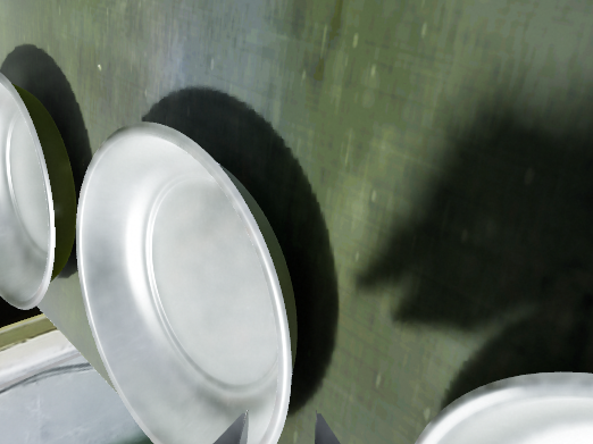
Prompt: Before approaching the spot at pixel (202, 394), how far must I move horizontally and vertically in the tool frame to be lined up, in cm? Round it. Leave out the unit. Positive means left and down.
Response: [4, 5]

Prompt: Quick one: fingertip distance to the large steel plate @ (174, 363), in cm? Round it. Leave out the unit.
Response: 15

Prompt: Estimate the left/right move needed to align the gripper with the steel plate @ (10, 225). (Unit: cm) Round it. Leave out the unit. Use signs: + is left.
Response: 22

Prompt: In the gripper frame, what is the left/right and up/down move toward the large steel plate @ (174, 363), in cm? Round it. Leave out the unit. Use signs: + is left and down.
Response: [6, 4]

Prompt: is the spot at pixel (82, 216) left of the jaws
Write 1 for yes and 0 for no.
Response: 1

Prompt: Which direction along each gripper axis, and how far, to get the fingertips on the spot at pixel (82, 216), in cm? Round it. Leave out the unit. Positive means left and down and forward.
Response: [11, -4, 13]

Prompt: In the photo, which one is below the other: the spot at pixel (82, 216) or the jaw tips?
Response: the jaw tips

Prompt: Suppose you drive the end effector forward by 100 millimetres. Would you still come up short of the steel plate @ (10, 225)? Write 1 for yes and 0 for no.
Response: 1

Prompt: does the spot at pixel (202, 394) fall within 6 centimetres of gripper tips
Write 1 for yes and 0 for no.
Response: 0

